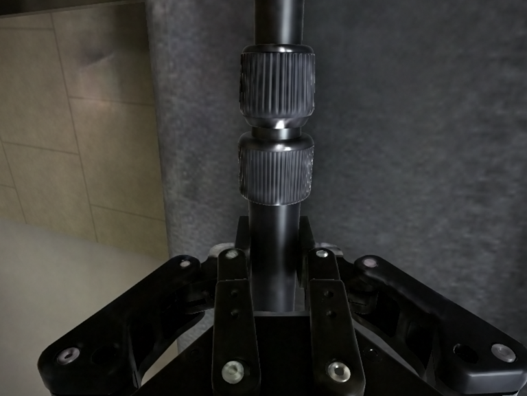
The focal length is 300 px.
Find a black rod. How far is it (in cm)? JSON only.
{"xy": [270, 67], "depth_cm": 10.9}
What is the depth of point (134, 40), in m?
0.667
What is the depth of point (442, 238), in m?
0.167
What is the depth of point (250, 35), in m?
0.154
